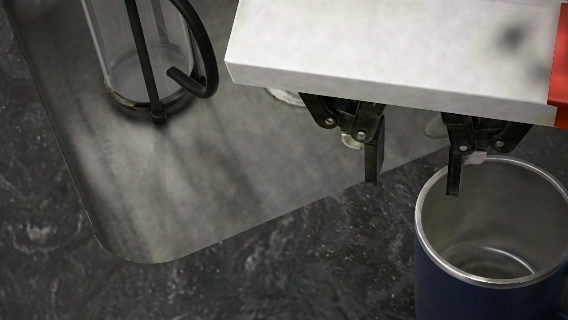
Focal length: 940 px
Which is nearer in depth, point <344, 262> or the black french press at <151, 41>? -> point <344, 262>
Do you think point <406, 209> or point <219, 161> is closer to the camera? -> point <406, 209>
The black french press at <151, 41> and point <406, 209>: distance? -> 33.2 cm
Depth-wise, which is further back, point <219, 24> or point <237, 303>? -> point <219, 24>
Calculate the distance from point <528, 166> to point <237, 303>. -> 20.8 cm
How far back is point <528, 166> relative to point <488, 49>, as seen by the camera? -> 22.4 cm
